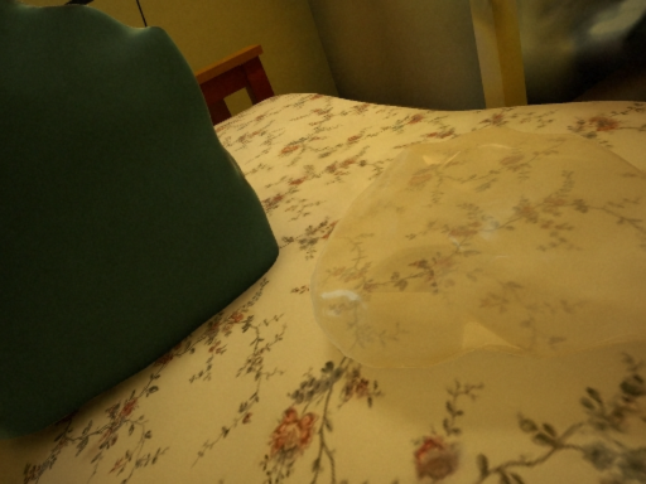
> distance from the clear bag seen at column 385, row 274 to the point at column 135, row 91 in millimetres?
Just about 265 mm.
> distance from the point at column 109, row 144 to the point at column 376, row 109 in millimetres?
Just about 529 mm.
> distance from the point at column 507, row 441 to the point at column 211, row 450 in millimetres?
Just about 205 mm.
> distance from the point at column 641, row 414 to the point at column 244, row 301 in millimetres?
Just about 335 mm.
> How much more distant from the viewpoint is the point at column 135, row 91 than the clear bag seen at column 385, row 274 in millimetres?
Something like 106 mm.
